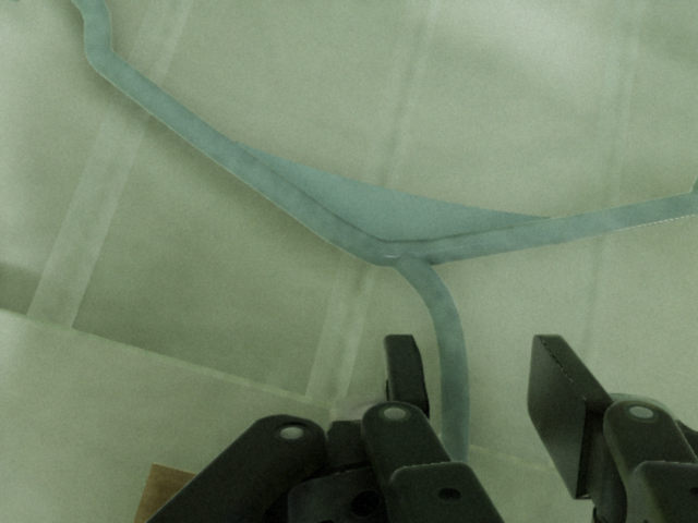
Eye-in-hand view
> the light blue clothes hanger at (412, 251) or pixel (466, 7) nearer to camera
the light blue clothes hanger at (412, 251)
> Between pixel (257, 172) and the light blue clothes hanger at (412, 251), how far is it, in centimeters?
about 4.6 centimeters
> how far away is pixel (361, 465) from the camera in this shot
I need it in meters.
about 0.117 meters
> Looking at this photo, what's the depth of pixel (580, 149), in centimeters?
about 25.9 centimeters
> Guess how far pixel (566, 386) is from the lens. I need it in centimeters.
about 14.2 centimeters
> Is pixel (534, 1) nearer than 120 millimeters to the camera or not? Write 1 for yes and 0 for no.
0
